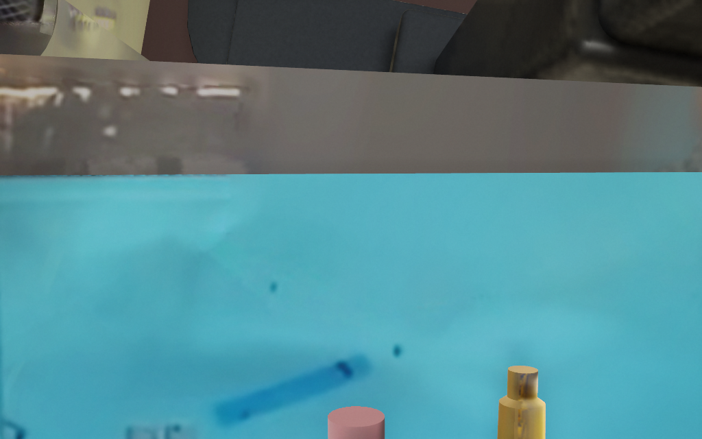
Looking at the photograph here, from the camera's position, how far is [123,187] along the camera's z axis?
0.13 m

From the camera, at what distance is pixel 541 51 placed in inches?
11.77

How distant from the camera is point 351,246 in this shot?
12.7 centimetres

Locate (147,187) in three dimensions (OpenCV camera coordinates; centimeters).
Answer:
(-4.2, -0.7, 12.6)

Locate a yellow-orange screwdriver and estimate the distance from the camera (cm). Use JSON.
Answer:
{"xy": [528, 418], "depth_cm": 12.1}

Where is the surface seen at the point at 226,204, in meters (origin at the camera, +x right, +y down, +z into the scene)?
(-0.026, -0.003, 0.126)

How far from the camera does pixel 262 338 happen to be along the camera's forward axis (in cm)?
12.7

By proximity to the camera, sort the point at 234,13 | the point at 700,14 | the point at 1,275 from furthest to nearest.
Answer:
the point at 234,13 > the point at 700,14 > the point at 1,275

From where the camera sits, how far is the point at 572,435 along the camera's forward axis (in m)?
0.13

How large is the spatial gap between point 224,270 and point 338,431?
1.66 inches

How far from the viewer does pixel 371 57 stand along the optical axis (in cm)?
82.7

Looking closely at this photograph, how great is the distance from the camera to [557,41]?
27.7cm

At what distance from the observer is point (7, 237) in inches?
4.94

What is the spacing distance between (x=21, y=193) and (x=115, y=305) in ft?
0.10

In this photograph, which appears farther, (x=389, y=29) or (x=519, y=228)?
(x=389, y=29)

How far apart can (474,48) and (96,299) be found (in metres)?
0.42

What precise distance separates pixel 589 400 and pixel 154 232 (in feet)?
0.32

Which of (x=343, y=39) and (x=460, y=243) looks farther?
(x=343, y=39)
